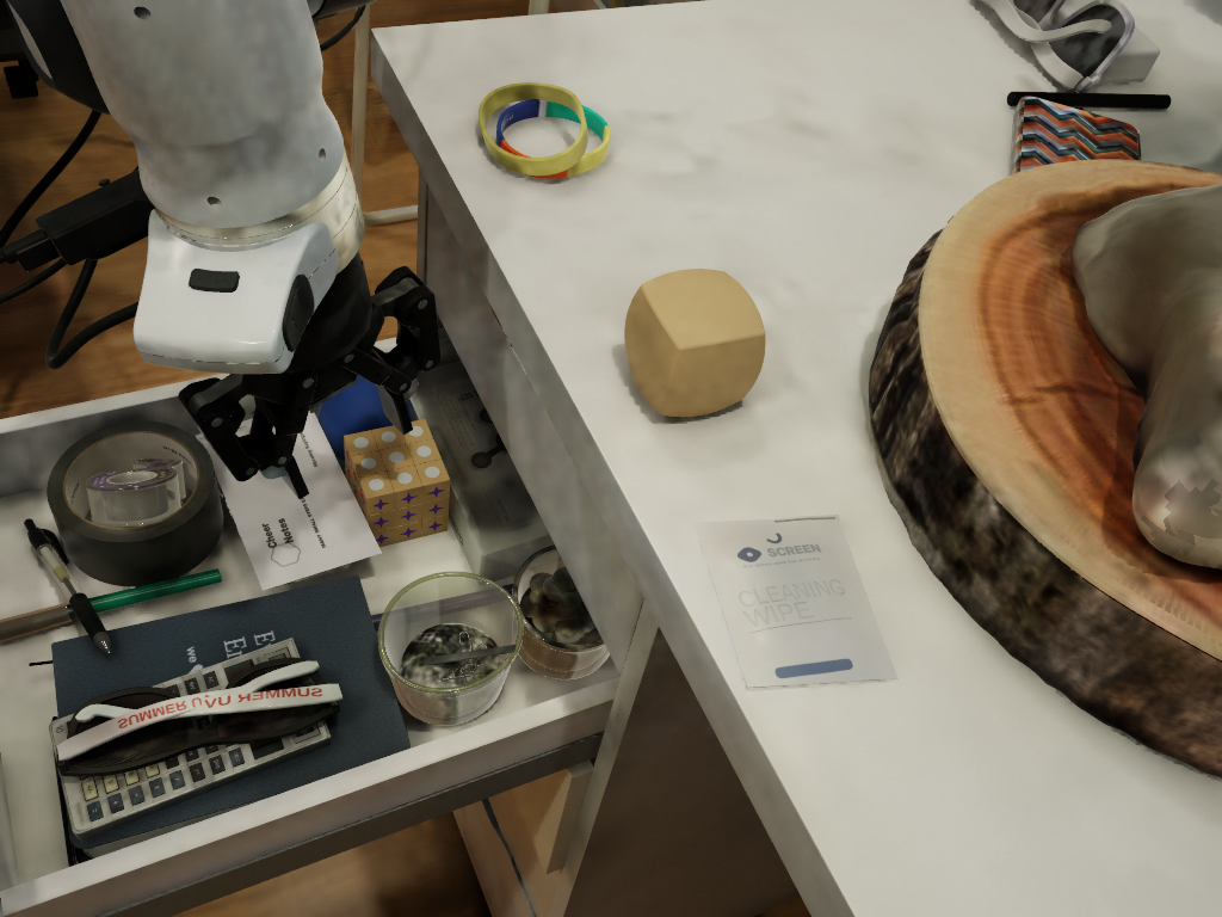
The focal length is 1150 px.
Planning a pinch grasp: is the light tan block seen at (678, 364) narrower than the 10cm finger gap?
Answer: yes
Measure the straight-line distance from the light tan block seen at (678, 364) to the purple tape dispenser seen at (149, 493).
Answer: about 36.8cm
